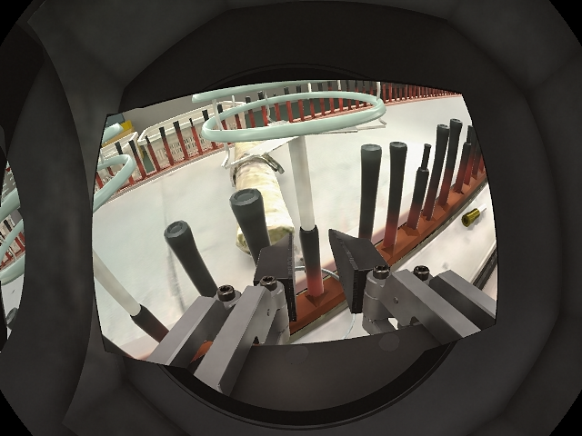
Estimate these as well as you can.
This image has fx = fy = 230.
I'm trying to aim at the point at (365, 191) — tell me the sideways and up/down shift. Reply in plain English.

That's 54 mm to the right and 14 mm up.

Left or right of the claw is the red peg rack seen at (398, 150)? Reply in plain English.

Should be right.

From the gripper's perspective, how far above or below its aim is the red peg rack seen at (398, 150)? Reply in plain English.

Estimate: 52 mm up.

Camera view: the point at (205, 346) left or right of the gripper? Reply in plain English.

From what I can see, left.

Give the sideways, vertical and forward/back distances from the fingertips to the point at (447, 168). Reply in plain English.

That's 219 mm to the right, 35 mm up and 165 mm forward.

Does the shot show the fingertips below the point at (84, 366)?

No.

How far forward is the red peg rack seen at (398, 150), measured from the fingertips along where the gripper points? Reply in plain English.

Roughly 78 mm ahead of the tips.

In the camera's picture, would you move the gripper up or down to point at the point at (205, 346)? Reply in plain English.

It's down.

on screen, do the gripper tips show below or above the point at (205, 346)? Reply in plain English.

The gripper tips appear above the point at (205, 346) in the image.

